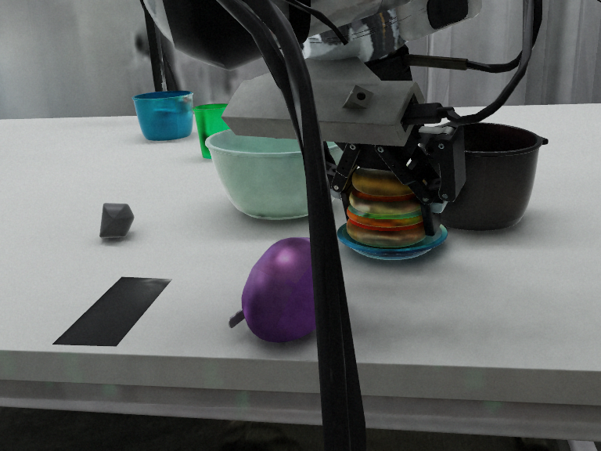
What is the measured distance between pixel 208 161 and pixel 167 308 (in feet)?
1.546

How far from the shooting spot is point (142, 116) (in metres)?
1.043

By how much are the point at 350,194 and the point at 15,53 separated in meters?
1.246

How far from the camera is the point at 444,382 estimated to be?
363 mm

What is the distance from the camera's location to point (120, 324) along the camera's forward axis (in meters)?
0.430

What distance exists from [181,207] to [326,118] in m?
0.358

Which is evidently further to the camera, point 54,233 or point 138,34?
point 138,34

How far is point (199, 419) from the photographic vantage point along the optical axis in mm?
1561

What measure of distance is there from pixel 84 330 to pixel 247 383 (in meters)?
0.129

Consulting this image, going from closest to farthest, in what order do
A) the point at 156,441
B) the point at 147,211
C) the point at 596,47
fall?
the point at 147,211
the point at 596,47
the point at 156,441

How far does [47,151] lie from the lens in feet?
3.370

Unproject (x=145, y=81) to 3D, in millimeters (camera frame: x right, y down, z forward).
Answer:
(-373, -349, 1440)

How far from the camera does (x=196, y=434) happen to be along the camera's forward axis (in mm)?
1504

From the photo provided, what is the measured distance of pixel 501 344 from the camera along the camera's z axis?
0.377 metres

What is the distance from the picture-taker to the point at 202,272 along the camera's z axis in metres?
0.508

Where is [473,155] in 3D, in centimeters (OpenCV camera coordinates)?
(15.4, -6.2, 52.5)

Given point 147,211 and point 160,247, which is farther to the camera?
point 147,211

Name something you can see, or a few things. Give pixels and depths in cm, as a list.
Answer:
- grey block (112, 216): 58.1 cm
- blue pot (168, 109): 103.1 cm
